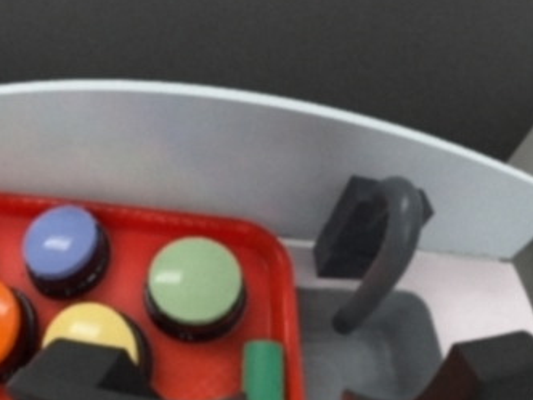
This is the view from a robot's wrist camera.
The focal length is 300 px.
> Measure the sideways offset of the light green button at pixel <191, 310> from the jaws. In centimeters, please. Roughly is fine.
Looks like 7 centimeters left.
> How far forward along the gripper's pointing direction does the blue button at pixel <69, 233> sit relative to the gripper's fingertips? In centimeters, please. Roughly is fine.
Close to 8 centimeters.
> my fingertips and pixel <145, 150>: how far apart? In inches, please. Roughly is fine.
Something like 8 inches.
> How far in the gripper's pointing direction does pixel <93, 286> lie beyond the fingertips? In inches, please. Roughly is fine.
3 inches ahead.
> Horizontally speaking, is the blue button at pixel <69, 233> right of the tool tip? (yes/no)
no
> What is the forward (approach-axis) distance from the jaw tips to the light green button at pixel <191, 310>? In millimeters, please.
Approx. 64 millimeters.
